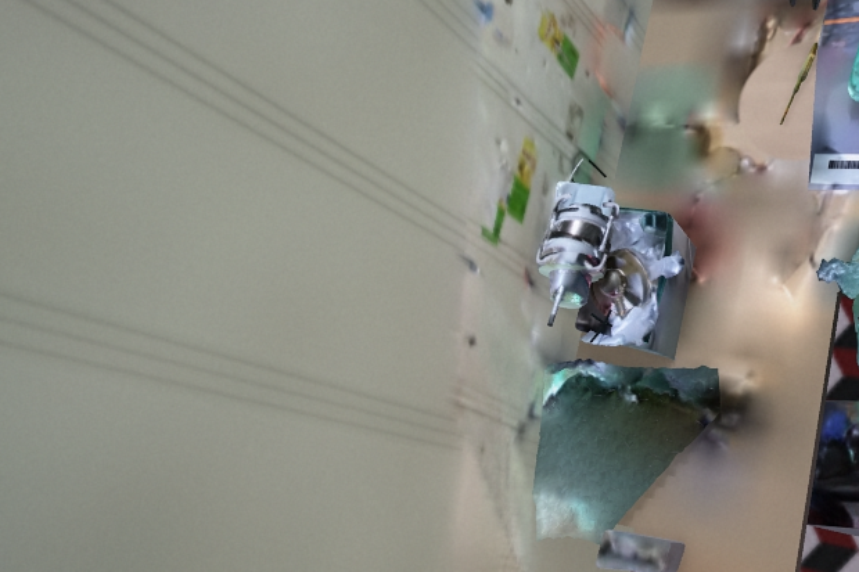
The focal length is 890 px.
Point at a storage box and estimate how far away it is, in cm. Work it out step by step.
Pixel: (653, 245)
Edge pixels: (624, 345), (650, 210)
Size in the image = sqrt((650 - 624)^2 + (345 - 210)^2) = 137 px
Real size: about 16.7 cm
Depth = focal length * real size / size in the image = 890 * 16.7 / 137 = 108.5 cm
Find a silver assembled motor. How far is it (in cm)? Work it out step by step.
Pixel: (581, 213)
Edge pixels: (543, 236), (607, 255)
Size in the image = sqrt((607 - 543)^2 + (255 - 236)^2) = 67 px
Real size: about 8.3 cm
Depth = focal length * real size / size in the image = 890 * 8.3 / 67 = 110.3 cm
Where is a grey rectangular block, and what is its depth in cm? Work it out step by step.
Pixel: (614, 542)
Edge pixels: (599, 547), (681, 559)
Size in the image = sqrt((681 - 599)^2 + (559 - 547)^2) = 83 px
Real size: about 10.1 cm
Depth = focal length * real size / size in the image = 890 * 10.1 / 83 = 108.3 cm
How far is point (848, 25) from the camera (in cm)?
120.6
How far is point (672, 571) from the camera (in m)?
1.09
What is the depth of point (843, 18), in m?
1.21
